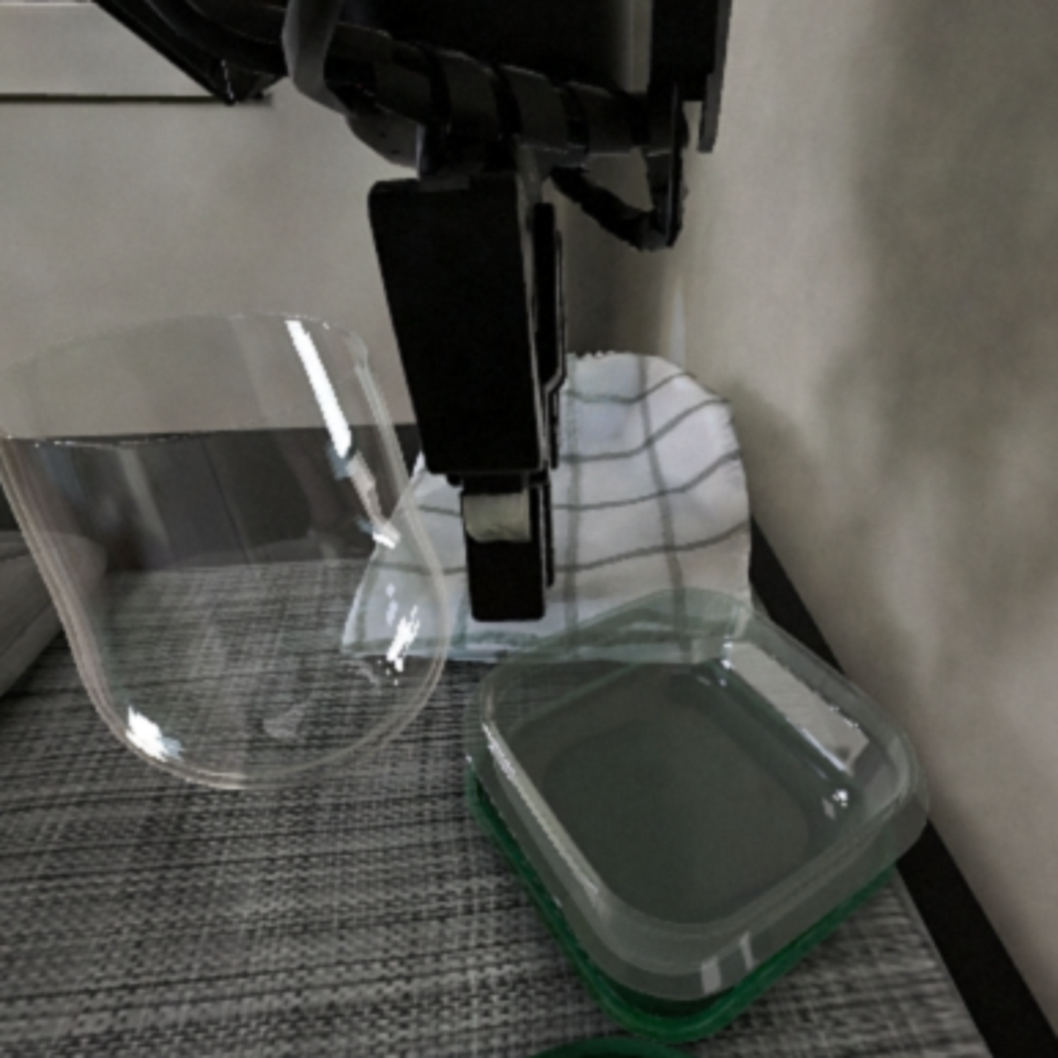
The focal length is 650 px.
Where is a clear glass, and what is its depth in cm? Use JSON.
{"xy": [245, 497], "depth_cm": 11.5}
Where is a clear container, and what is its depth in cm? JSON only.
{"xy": [744, 774], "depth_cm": 17.9}
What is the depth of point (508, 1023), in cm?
14.0
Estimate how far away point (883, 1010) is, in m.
0.143
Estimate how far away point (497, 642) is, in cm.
20.9
